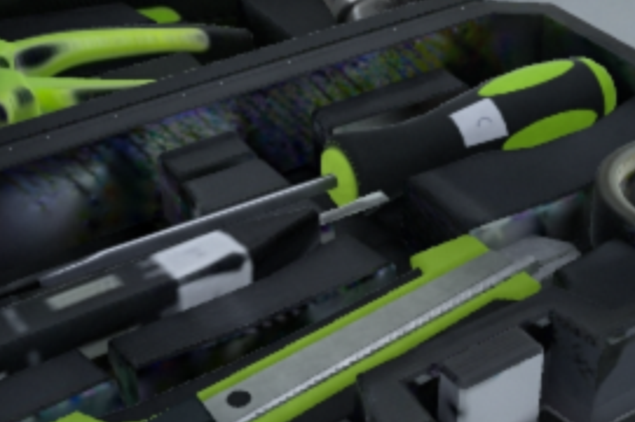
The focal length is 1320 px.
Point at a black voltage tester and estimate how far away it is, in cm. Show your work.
Pixel: (197, 270)
Edge pixels: (123, 265), (144, 325)
Span in the image = sqrt((144 - 123)**2 + (325 - 265)**2) = 64 px
Actual span ~ 1.6 cm
Depth = focal length * actual span / span in the image = 1320 * 1.6 / 64 = 33.0 cm
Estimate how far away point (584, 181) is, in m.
0.353
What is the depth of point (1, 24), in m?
0.433
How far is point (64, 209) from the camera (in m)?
0.353
